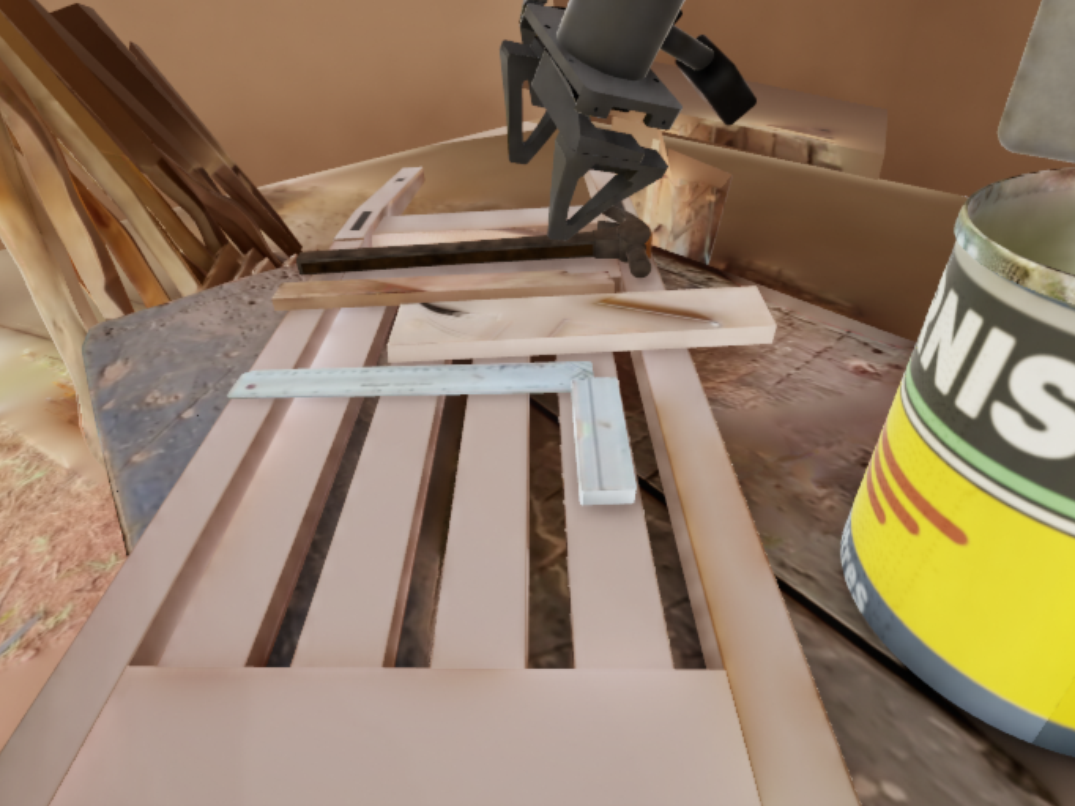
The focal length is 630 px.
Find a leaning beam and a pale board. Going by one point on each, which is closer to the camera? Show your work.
Leaning beam: at (65, 202), depth: about 103.4 cm
Pale board: at (412, 322), depth: about 52.6 cm
Comparison: 52.6 < 103.4
Closer to the camera: pale board
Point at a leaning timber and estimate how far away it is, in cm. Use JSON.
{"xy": [81, 141], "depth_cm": 113.9}
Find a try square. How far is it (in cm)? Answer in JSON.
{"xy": [604, 406], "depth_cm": 41.9}
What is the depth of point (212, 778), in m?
0.26
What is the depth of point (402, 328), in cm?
51.8
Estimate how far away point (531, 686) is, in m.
0.28
